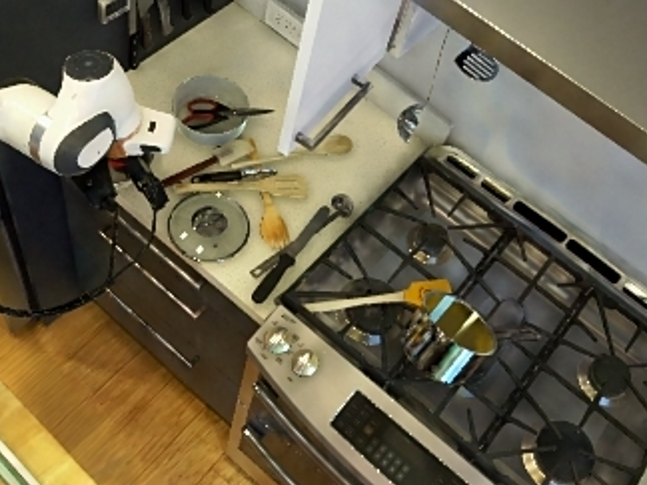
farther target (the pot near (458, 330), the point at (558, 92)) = The pot near (458, 330)
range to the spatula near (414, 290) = 1.66 m
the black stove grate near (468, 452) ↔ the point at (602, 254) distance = 0.56 m
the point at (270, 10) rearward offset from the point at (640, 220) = 0.31 m
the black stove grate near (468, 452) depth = 1.53 m
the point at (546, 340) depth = 1.76 m
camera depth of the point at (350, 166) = 1.86 m
